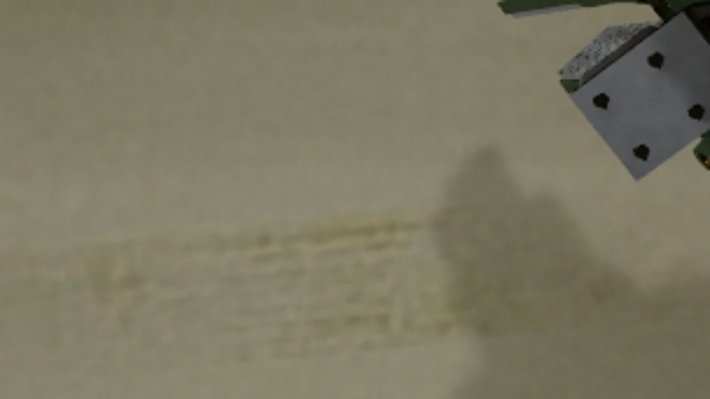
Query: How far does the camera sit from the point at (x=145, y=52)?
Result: About 81.7 cm
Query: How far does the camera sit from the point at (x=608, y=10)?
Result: About 80.9 cm
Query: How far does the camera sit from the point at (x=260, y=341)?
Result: About 77.0 cm
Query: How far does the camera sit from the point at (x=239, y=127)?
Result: About 80.3 cm
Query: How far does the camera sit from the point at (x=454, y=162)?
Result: About 79.1 cm
